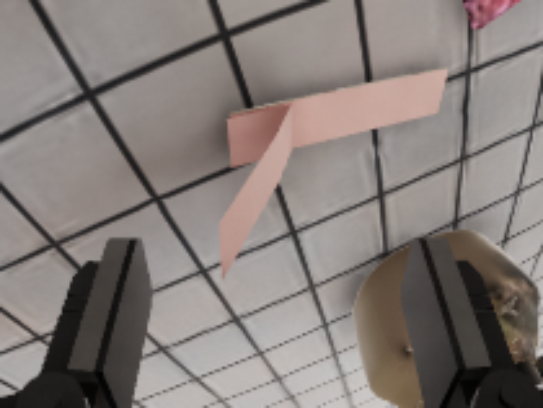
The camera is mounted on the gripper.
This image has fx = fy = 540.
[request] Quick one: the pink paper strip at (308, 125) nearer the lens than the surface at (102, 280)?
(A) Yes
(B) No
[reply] (B) No
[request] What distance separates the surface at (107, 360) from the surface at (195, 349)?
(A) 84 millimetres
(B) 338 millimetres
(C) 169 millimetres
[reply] (C) 169 millimetres
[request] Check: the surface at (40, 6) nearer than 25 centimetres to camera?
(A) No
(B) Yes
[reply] (B) Yes
